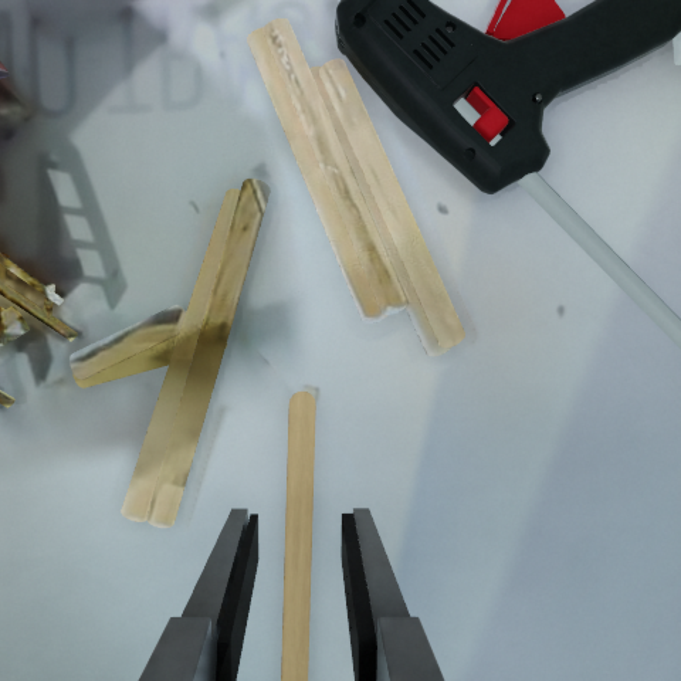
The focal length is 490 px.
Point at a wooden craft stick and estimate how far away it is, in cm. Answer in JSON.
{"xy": [138, 341], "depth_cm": 19.5}
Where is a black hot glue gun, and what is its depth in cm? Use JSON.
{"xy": [495, 126], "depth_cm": 17.8}
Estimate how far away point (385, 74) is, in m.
0.180
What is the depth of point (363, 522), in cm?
11.7
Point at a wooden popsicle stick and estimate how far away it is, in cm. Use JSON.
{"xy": [298, 535], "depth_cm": 19.6}
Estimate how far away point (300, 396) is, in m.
0.196
